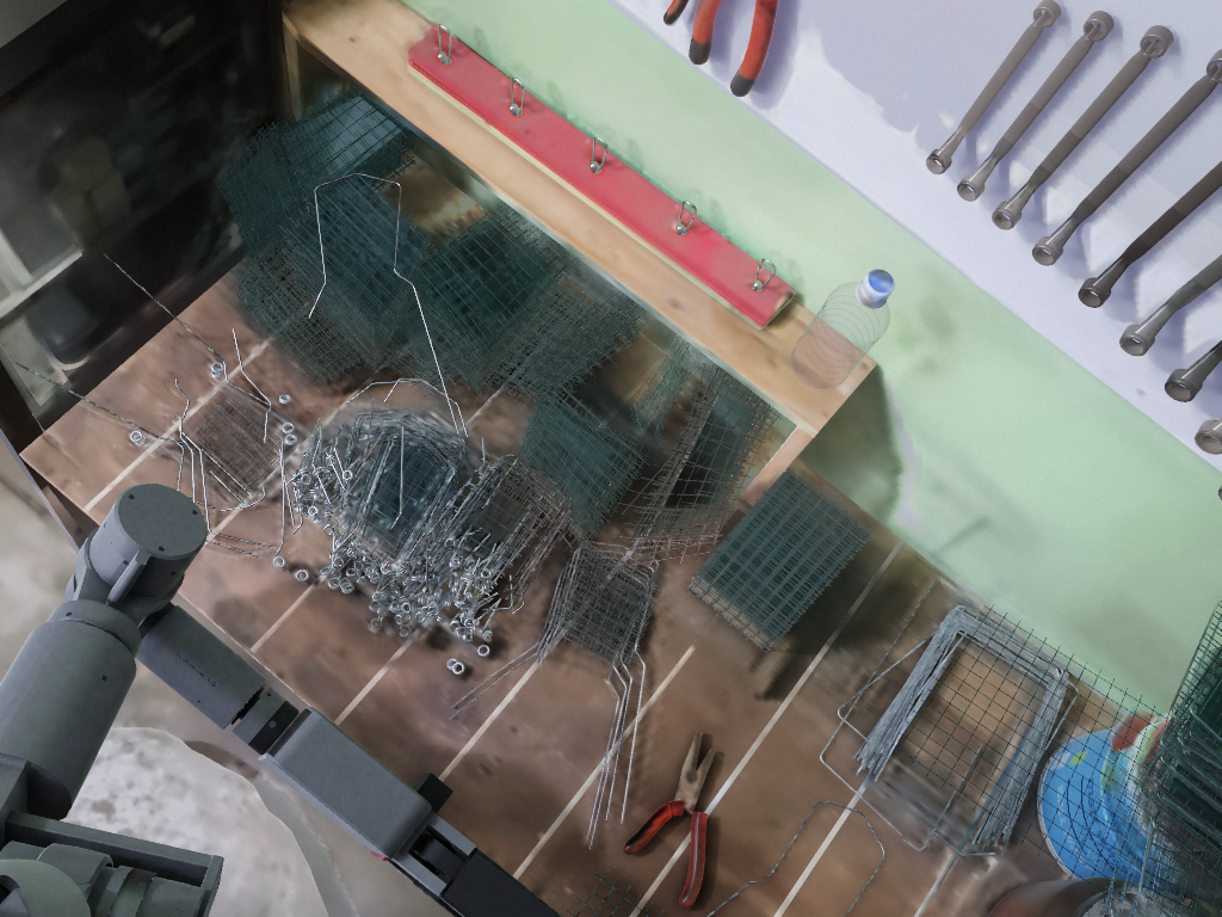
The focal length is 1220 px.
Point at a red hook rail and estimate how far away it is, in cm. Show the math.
Location: (605, 185)
Opposite edges: (417, 39), (781, 309)
Span in the image = √((781 − 417)² + (309 − 39)²) = 453 px
Actual span ≈ 36.8 cm
Distance = focal length × actual span / span in the image = 1220 × 36.8 / 453 = 99.1 cm
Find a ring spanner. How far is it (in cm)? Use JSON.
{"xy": [1204, 191], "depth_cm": 63.7}
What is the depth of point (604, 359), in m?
1.13
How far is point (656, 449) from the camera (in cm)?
111.7
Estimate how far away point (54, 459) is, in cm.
102.1
